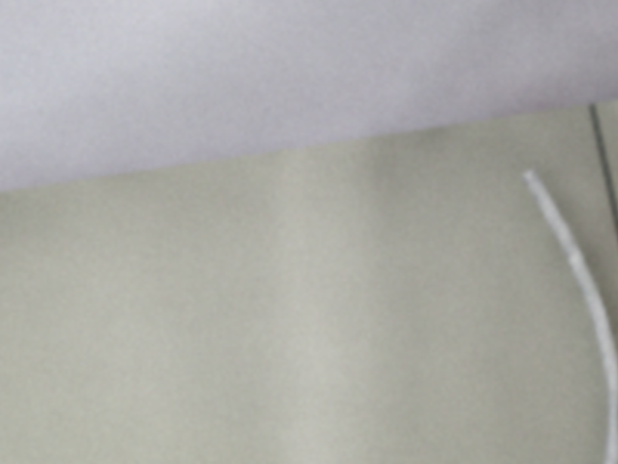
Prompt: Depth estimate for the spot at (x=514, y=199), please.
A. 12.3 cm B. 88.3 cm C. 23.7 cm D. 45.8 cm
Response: C. 23.7 cm

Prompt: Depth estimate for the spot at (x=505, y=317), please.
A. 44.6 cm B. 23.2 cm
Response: B. 23.2 cm

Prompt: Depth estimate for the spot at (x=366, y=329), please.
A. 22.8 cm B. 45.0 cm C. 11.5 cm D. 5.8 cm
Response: A. 22.8 cm

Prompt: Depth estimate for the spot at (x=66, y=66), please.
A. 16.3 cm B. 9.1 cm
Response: A. 16.3 cm

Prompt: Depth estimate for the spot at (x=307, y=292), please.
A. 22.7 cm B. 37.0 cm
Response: A. 22.7 cm

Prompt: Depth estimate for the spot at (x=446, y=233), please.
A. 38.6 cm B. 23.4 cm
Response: B. 23.4 cm

